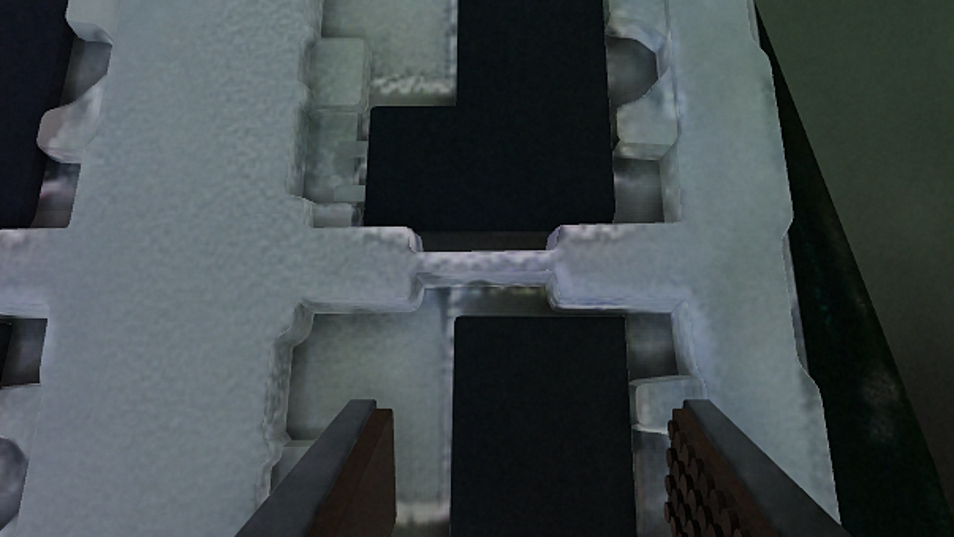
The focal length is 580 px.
- distance, fingertips to the spot at column 456, row 373: 0.032 m.
- claw tip to the spot at column 557, row 290 distance: 0.040 m.
